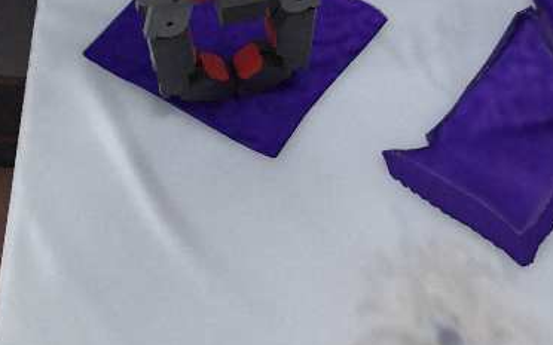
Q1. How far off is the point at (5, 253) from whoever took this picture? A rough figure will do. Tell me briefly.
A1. Roughly 83 centimetres from the viewpoint.

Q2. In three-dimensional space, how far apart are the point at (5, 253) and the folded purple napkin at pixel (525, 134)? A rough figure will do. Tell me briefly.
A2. ~52 centimetres

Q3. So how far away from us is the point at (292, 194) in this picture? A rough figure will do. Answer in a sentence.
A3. The point at (292, 194) sits about 88 centimetres away.

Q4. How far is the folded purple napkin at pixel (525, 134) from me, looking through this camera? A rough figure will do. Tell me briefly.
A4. Approximately 91 centimetres.

